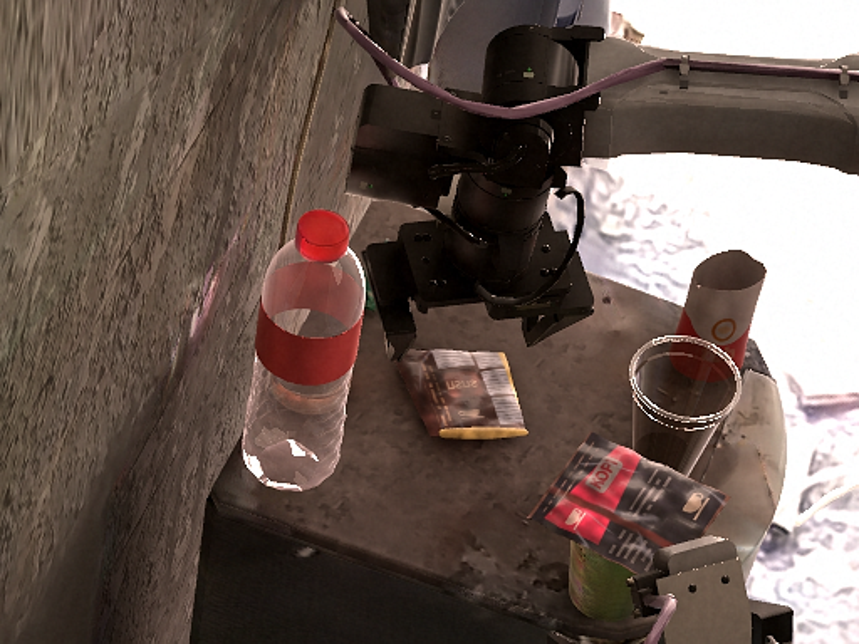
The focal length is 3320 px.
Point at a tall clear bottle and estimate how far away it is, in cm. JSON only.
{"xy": [302, 406], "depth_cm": 209.6}
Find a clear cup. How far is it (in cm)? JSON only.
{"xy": [692, 384], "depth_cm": 220.3}
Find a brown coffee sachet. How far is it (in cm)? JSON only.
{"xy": [457, 408], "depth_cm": 222.5}
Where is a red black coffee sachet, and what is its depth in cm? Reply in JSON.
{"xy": [638, 520], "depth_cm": 207.4}
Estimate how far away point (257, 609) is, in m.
2.219
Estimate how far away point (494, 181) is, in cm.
203.8
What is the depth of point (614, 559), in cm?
205.5
